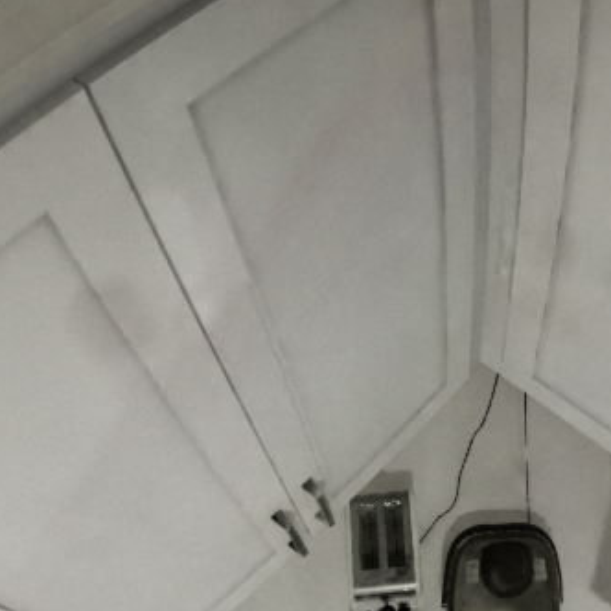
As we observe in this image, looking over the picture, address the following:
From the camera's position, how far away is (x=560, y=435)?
1.696m

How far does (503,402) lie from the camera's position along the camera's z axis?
1.777 m

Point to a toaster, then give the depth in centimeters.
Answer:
[389,578], 138.9 centimeters

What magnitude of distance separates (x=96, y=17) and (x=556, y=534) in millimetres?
1536

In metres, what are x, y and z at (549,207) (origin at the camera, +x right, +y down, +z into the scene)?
(0.299, -0.116, 0.840)

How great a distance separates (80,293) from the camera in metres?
0.506

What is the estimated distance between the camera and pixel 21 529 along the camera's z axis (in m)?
0.604

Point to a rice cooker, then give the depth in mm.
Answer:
(490, 586), 1322 mm

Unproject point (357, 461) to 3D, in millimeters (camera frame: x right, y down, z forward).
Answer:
(82, 241, 1097)

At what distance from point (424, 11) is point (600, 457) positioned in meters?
1.358

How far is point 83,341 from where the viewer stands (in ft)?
1.756

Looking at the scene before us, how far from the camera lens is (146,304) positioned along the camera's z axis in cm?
55.2

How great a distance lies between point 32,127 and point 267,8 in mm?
189

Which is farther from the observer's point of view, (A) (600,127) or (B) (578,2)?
(A) (600,127)

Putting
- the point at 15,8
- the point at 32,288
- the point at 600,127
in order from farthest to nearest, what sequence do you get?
the point at 600,127, the point at 32,288, the point at 15,8

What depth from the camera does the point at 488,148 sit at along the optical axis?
877 millimetres

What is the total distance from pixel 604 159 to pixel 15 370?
0.620m

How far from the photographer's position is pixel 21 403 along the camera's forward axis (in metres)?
0.522
